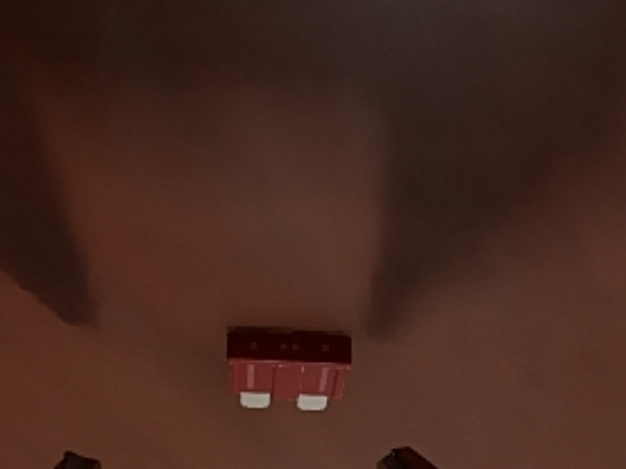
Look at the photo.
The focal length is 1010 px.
lens-to-spot at [121, 175] distance:
12.9 cm
the red fuse seen at [277, 361] observed depth:
15.6 cm
depth reading for the spot at [32, 277]:
14.6 cm
the spot at [568, 463] depth (from camera):
19.5 cm
the red fuse seen at [277, 361] / the spot at [570, 241] distance:
4.6 cm
distance camera to the spot at [141, 384]:
17.1 cm
the spot at [570, 241] depth:
14.1 cm
